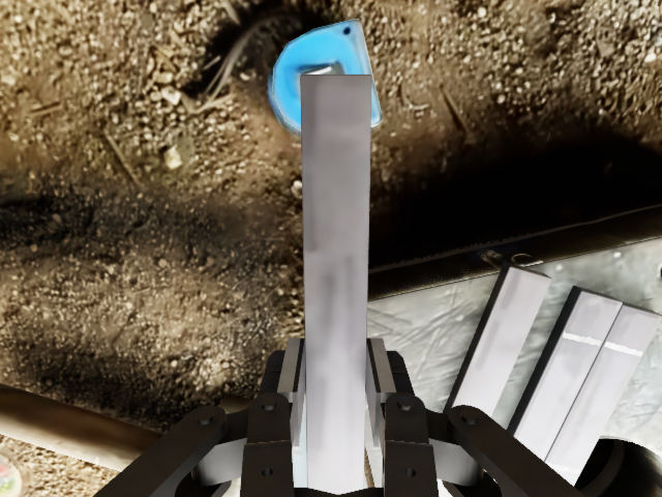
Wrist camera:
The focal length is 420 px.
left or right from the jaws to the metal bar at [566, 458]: right
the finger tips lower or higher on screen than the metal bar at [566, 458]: higher
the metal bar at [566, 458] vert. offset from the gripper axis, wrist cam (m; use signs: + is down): +0.102
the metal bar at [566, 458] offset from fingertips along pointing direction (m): 0.056
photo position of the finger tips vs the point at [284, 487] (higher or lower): higher
